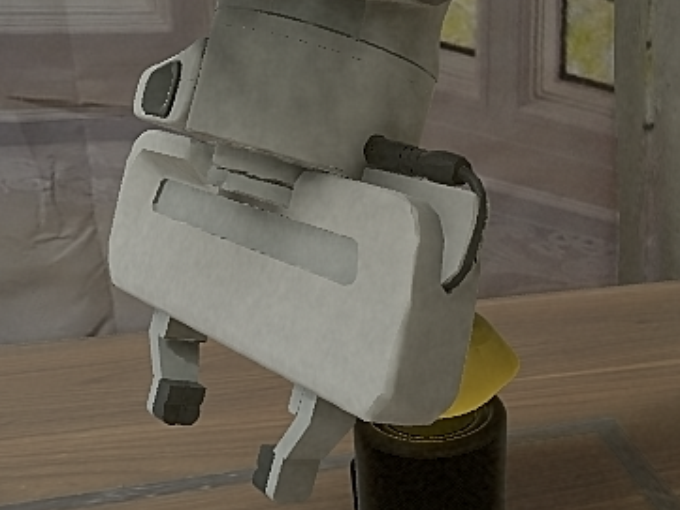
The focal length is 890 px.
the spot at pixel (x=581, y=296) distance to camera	33.2 inches.
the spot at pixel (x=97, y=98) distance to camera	29.6 inches.
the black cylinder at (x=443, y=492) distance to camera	16.8 inches.
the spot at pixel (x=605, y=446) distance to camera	23.1 inches.
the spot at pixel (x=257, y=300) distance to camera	13.2 inches.
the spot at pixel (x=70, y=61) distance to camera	29.1 inches.
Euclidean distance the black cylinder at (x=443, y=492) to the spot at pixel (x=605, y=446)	8.2 inches.
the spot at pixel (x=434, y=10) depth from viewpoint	13.1 inches.
